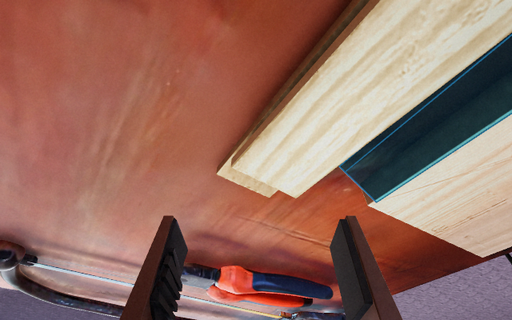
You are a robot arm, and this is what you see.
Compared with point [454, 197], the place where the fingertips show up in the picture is lower.
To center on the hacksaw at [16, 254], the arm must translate left.
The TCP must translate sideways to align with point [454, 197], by 124 millimetres right.
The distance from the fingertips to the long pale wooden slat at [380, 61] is 91 millimetres.
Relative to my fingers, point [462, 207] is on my right.
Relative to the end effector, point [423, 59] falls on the right.
